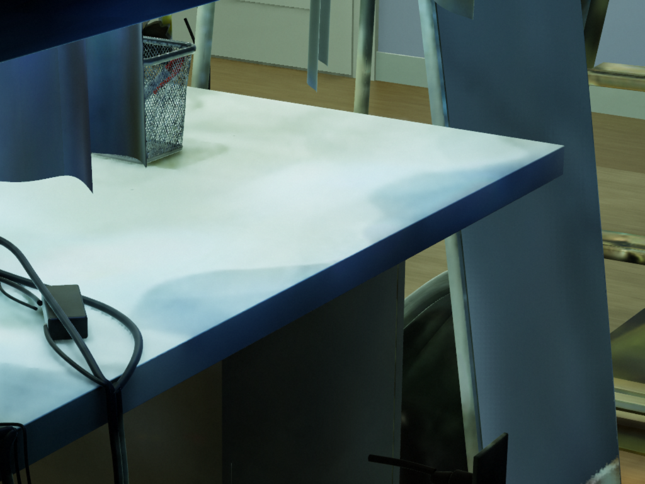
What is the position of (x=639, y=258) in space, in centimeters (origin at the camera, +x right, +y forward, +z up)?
(51.1, 313.6, -2.6)

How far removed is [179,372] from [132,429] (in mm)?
427

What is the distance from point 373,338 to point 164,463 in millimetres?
304

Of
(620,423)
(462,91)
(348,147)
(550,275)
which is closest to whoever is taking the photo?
(348,147)

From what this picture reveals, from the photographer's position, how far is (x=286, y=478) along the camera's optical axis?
6.383 ft

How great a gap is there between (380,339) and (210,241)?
0.42 meters

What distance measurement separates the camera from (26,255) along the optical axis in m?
1.66

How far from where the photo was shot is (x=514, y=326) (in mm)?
2403

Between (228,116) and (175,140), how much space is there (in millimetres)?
147

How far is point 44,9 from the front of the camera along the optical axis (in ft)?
4.07

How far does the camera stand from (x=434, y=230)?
179.4 cm

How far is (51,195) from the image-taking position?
1830 mm

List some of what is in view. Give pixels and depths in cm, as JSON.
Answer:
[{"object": "gray pen holder", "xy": [153, 150], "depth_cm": 193.6}]

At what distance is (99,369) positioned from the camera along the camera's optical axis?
4.549 ft

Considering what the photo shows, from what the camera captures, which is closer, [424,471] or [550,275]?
[424,471]

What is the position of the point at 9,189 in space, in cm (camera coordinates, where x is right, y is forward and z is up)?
(-29.8, 184.7, 5.0)

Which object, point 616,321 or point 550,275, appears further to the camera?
point 616,321

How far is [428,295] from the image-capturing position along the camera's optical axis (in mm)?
2506
